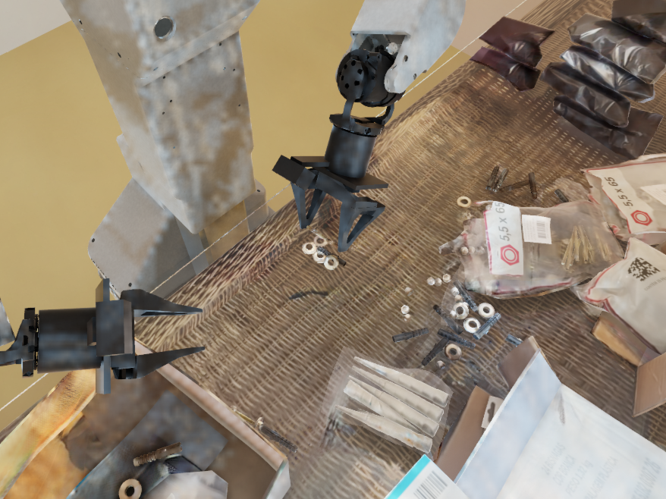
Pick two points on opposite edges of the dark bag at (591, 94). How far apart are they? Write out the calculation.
Physical size: about 16.1 cm
Edge pixels: (546, 66), (628, 117)
Size in the image = sqrt((628 - 546)^2 + (117 - 66)^2) = 97 px
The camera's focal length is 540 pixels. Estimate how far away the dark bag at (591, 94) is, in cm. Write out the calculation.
Depth = focal length * physical size / size in the image = 540 * 16.1 / 97 = 89.6 cm
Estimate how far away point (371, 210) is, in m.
0.669
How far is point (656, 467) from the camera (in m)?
0.539
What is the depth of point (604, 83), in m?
0.903
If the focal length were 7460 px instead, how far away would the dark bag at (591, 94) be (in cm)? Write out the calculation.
Depth = focal length * physical size / size in the image = 7460 * 16.1 / 97 = 1238.2 cm
